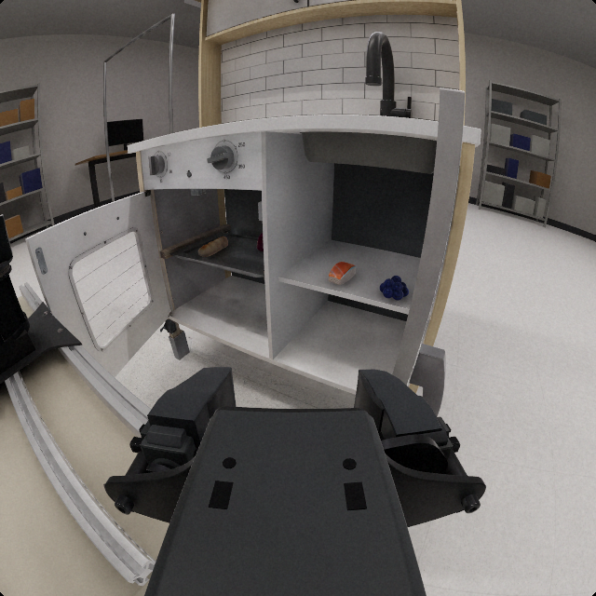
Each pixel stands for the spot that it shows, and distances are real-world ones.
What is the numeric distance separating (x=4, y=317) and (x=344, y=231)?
651 mm

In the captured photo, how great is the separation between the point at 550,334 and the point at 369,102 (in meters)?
1.084

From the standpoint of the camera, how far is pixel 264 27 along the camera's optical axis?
1.539 ft

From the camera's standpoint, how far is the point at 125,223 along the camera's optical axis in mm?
489

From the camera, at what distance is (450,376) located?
70.6 centimetres

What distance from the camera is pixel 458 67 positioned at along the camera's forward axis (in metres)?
0.370

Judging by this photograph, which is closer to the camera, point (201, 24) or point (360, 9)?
point (360, 9)

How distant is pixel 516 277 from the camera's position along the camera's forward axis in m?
1.313

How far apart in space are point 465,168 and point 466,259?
4.878 ft

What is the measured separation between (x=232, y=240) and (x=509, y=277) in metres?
1.462

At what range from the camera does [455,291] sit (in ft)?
3.778

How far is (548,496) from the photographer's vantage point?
342mm

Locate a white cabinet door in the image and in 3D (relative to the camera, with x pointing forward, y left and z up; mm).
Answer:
[447, 132], at (76, -50, 55)

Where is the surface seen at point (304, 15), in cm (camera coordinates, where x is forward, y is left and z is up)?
(40.9, -1.5, 60.9)

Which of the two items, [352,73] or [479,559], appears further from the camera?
[352,73]

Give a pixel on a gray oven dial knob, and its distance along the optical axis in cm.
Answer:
(219, 155), 38.9 cm

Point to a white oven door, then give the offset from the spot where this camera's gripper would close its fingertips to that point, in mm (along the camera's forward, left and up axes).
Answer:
(122,264), offset (383, 348, 102)

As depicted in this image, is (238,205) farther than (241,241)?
Yes

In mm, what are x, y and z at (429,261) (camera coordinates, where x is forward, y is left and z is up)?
(100, -49, 14)

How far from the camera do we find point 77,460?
0.497 ft
